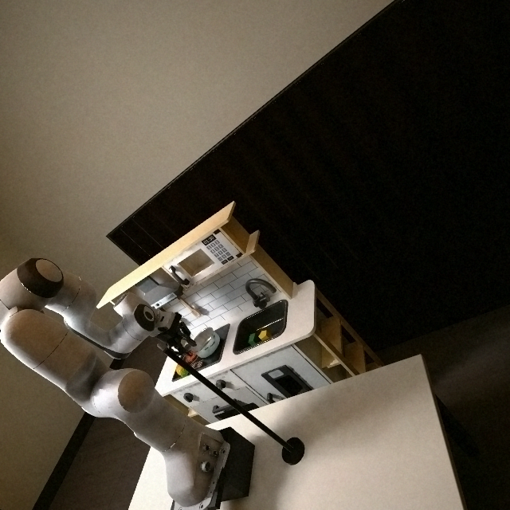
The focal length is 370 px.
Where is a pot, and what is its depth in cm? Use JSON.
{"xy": [204, 344], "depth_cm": 151.7}
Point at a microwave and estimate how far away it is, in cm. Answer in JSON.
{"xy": [190, 265], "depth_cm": 129.6}
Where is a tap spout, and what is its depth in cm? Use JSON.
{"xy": [251, 292], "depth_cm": 139.6}
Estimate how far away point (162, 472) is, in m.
1.326
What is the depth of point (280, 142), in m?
1.838
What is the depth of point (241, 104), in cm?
224.5
